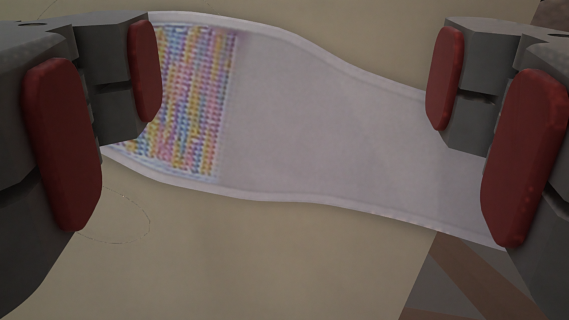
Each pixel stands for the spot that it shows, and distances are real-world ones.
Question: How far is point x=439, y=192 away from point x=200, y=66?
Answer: 12.2 cm

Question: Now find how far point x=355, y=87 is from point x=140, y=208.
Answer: 11.6 cm

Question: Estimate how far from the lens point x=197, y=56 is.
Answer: 16.3 cm

